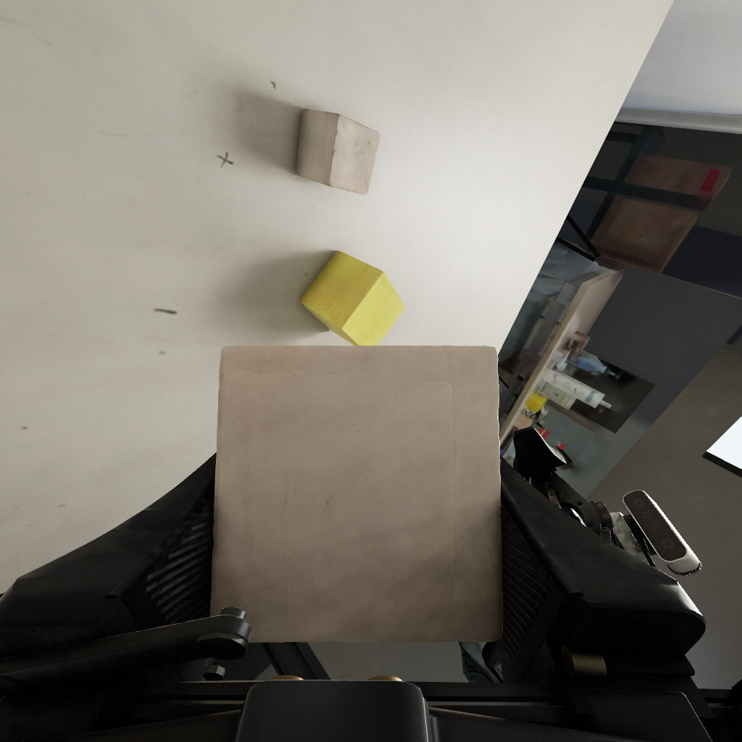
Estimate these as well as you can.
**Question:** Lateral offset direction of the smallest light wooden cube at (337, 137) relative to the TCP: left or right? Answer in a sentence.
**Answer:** The answer is left.

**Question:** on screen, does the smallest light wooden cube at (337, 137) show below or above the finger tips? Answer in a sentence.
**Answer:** The smallest light wooden cube at (337, 137) appears above the finger tips in the image.

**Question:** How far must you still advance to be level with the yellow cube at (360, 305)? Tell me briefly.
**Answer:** Something like 6.7 in.

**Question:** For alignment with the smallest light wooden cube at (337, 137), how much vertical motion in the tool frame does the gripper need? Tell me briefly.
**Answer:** 4.6 in up in the wrist view.

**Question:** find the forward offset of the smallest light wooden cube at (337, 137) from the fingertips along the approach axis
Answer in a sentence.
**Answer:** That'd be 6.2 in.

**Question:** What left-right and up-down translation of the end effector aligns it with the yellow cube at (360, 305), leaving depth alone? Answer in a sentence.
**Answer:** Adjust 0.2 in to the left and 0.1 in up.

